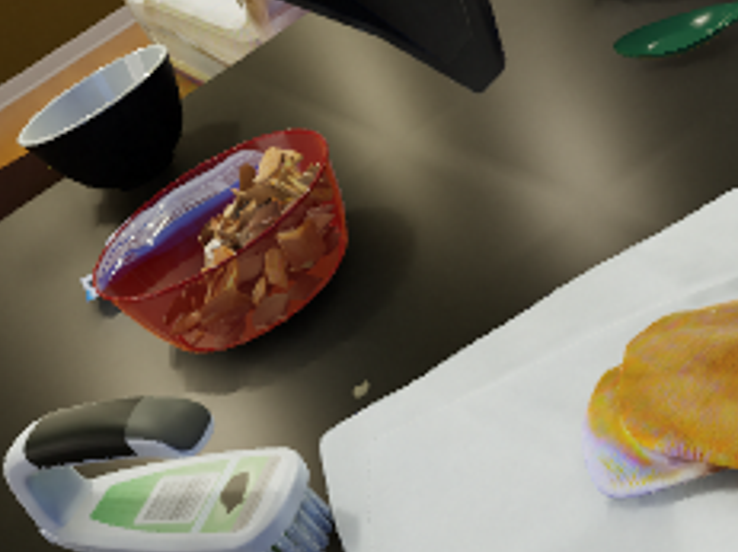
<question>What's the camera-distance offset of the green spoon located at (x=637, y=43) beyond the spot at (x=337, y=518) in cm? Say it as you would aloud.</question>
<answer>sixteen centimetres</answer>
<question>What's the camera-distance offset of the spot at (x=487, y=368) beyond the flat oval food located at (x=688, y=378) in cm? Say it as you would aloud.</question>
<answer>six centimetres</answer>
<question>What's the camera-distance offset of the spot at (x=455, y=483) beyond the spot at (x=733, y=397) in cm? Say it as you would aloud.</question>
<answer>four centimetres</answer>
